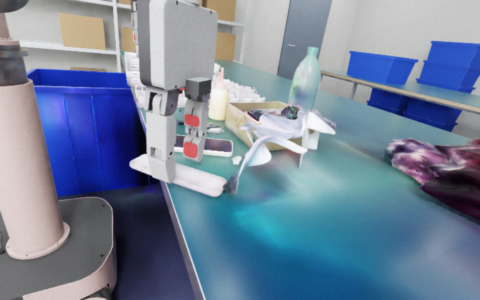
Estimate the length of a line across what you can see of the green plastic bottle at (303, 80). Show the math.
Physical size ~ 8.2 cm
Endpoints: (293, 78), (319, 84)
Size in pixels = sqrt((319 - 293)**2 + (84 - 78)**2) = 27 px
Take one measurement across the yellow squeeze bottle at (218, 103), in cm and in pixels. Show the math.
Physical size ~ 9.8 cm
Endpoints: (216, 119), (221, 89)
Size in pixels = sqrt((221 - 216)**2 + (119 - 89)**2) = 30 px
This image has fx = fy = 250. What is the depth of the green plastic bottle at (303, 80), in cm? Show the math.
Distance from the camera = focal length * physical size / size in pixels = 250 * 8.2 / 27 = 75.9 cm
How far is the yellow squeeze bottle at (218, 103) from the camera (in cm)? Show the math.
Distance from the camera = focal length * physical size / size in pixels = 250 * 9.8 / 30 = 81.7 cm
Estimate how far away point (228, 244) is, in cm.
33.2
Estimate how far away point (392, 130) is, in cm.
96.8
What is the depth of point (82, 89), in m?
1.342
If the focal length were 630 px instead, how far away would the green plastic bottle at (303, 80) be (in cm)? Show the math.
Distance from the camera = focal length * physical size / size in pixels = 630 * 8.2 / 27 = 191.3 cm
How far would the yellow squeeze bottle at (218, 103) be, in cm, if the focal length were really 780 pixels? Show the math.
Distance from the camera = focal length * physical size / size in pixels = 780 * 9.8 / 30 = 254.8 cm
